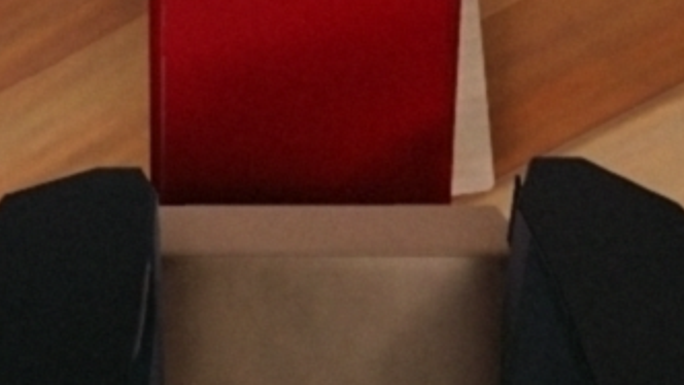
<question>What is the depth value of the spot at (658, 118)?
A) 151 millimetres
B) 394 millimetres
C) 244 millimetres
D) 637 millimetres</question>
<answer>C) 244 millimetres</answer>
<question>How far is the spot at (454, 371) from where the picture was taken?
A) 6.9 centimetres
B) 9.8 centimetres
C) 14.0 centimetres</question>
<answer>B) 9.8 centimetres</answer>
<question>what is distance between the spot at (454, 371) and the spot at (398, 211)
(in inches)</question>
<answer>0.6 inches</answer>
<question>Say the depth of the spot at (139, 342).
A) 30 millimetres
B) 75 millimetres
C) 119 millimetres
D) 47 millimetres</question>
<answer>B) 75 millimetres</answer>
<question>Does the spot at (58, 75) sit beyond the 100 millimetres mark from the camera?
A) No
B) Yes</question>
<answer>B) Yes</answer>
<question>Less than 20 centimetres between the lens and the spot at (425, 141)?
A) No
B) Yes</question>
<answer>B) Yes</answer>
